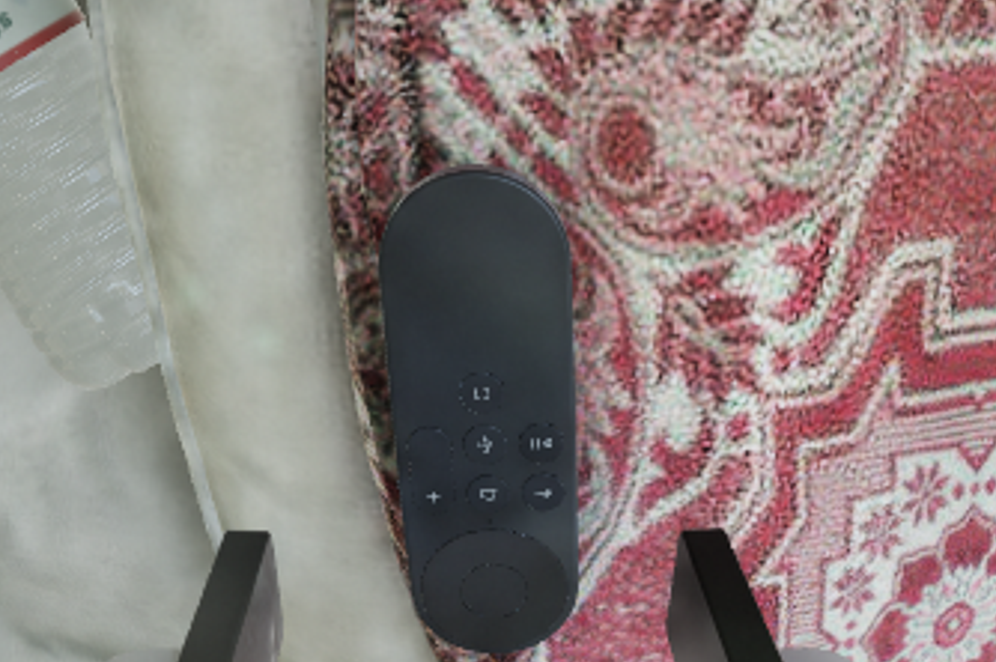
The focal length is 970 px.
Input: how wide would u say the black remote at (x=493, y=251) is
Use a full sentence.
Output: Side to side, the width of the black remote at (x=493, y=251) is about 3.8 cm.
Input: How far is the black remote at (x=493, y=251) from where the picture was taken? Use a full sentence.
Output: The distance between the lens and the black remote at (x=493, y=251) is 18.7 cm.
